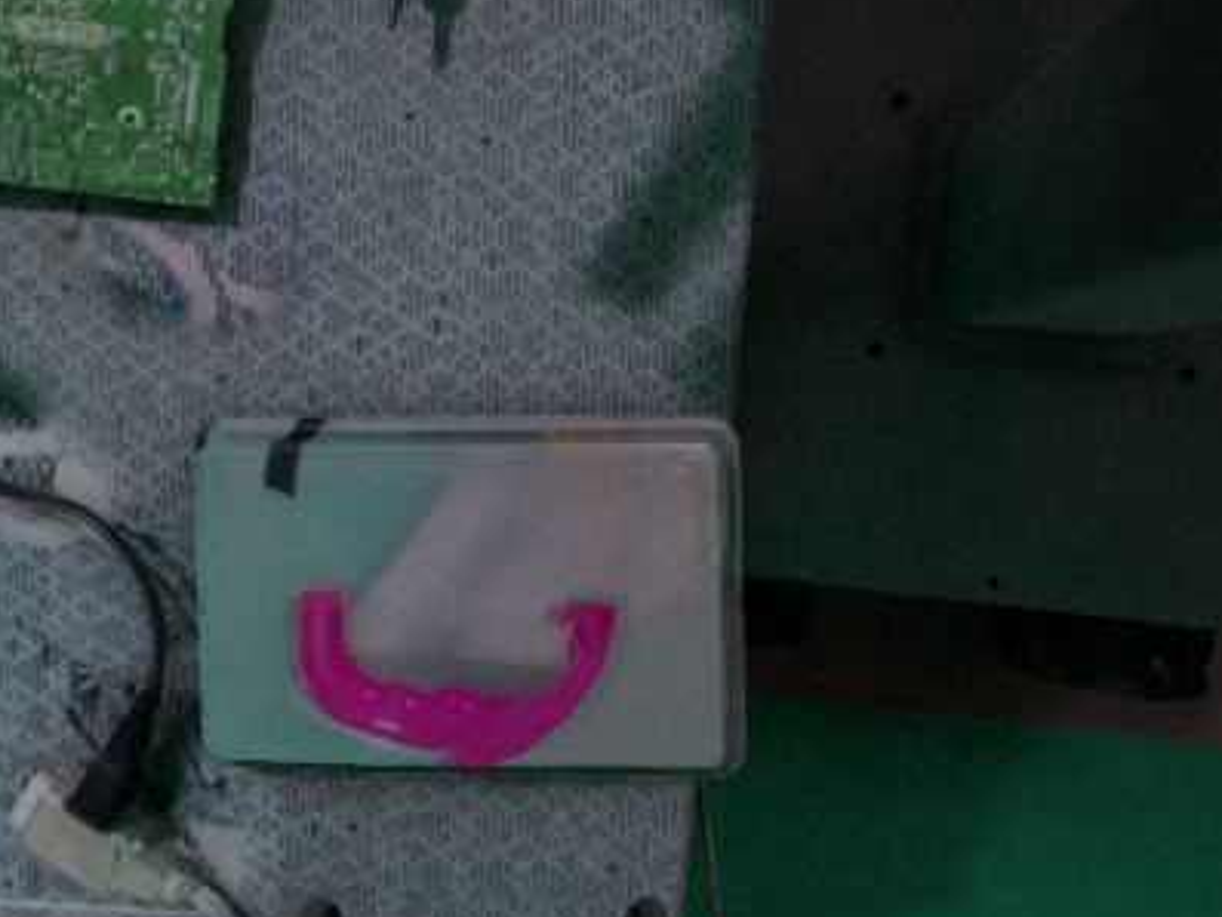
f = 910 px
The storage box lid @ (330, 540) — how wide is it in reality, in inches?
4.2
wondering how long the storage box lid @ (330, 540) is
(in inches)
6.6
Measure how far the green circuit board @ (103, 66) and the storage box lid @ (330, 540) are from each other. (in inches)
6.7
